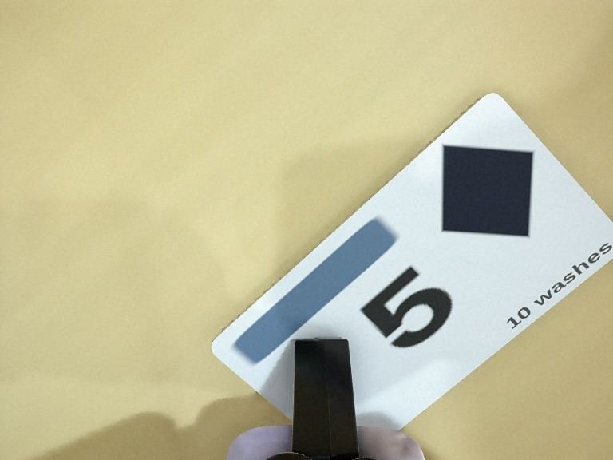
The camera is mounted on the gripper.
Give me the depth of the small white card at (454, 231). 14.3 cm, roughly.
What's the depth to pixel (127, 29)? About 12.9 cm.
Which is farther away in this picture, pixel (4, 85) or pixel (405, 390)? Pixel (405, 390) is further.
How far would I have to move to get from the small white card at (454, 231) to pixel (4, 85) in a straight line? Around 9.9 cm.
